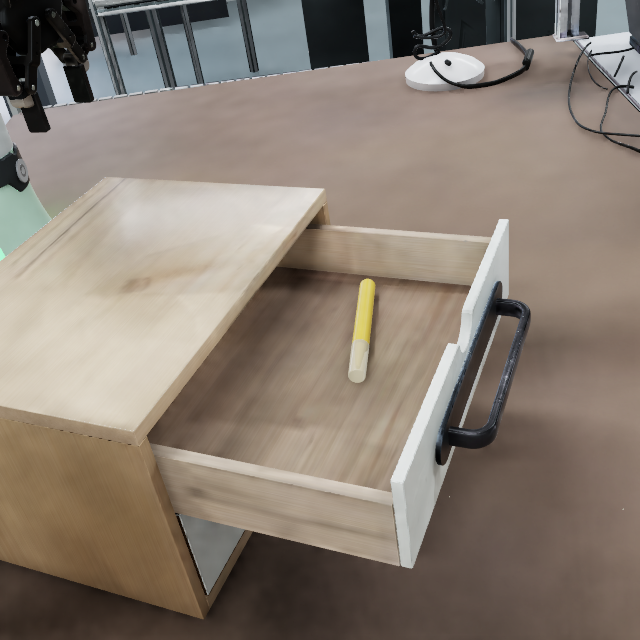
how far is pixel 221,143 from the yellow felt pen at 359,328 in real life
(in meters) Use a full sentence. The vector from the yellow felt pen at 359,328 to pixel 221,143 has a length of 0.845 m.
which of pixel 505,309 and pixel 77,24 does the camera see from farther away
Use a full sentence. In this photo, of pixel 505,309 and pixel 77,24, the more distant one is pixel 77,24.
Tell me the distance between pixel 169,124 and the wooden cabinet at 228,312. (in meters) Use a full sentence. The 3D distance between pixel 169,124 and the wooden cabinet at 228,312 comes to 1.031 m.
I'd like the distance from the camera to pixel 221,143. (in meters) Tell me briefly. The distance between the lens and pixel 221,143 is 1.434 m.
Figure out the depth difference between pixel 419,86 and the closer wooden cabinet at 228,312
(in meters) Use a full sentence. Relative to the camera, pixel 419,86 is deeper than the wooden cabinet at 228,312 by 0.894 m.
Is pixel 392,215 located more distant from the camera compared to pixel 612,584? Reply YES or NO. YES
